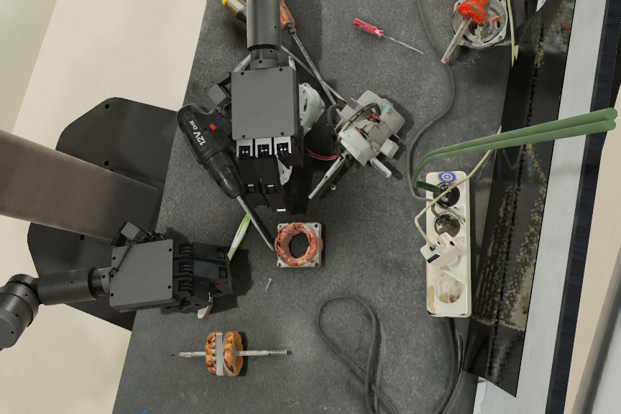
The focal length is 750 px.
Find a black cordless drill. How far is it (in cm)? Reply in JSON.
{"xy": [214, 146], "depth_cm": 126.4}
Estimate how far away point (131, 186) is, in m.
1.619
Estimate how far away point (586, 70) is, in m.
0.721
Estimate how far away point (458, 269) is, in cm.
107.9
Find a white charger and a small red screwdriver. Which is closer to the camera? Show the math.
White charger: at (447, 249), depth: about 101.7 cm
Small red screwdriver: at (366, 27), depth: about 123.0 cm
Compare the depths: 101.7 < 123.0
Answer: white charger
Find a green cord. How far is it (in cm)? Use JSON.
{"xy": [578, 126], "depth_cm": 35.7}
